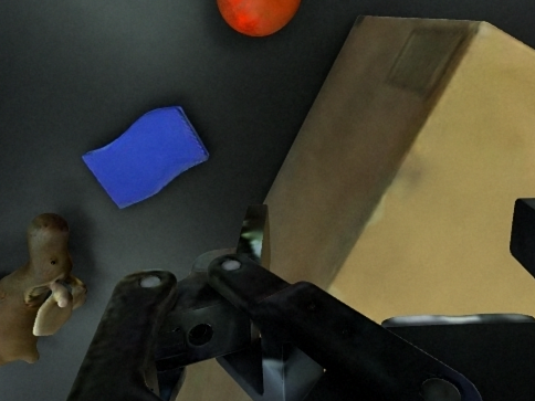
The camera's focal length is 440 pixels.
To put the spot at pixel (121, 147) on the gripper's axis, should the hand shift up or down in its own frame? down
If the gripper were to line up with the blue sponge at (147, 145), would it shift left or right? left
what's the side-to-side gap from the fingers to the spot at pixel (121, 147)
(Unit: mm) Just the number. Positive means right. -205
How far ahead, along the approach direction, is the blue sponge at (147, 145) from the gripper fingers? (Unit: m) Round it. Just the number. 0.29
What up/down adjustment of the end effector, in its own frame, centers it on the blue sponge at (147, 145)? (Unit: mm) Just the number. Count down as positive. 57
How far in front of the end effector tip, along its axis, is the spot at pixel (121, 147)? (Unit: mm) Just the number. 283
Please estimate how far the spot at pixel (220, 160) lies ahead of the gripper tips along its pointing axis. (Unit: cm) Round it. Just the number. 31
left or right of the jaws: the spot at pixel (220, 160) left
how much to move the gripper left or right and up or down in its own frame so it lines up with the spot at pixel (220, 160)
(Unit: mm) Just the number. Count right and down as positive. (-107, 81)
